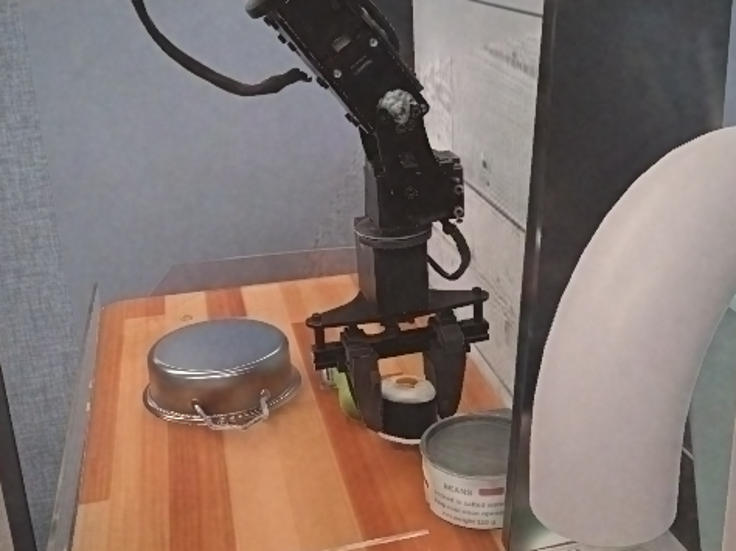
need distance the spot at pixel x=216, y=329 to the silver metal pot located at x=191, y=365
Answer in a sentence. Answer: Measured in 3D, the distance from the spot at pixel x=216, y=329 to the silver metal pot located at x=191, y=365 is 5.2 centimetres.
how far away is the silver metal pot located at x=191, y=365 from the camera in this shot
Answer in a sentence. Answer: From the lens, the silver metal pot located at x=191, y=365 is about 56.7 centimetres away.
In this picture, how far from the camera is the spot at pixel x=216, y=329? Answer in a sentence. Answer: Measured from the camera, the spot at pixel x=216, y=329 is 61.5 centimetres away.
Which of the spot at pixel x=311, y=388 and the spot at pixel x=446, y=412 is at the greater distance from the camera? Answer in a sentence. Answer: When the spot at pixel x=311, y=388 and the spot at pixel x=446, y=412 are compared by camera distance, the farther is the spot at pixel x=311, y=388.
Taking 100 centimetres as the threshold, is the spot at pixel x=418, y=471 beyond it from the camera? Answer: no
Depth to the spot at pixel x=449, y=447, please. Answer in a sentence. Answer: The spot at pixel x=449, y=447 appears at a camera distance of 47.0 centimetres.
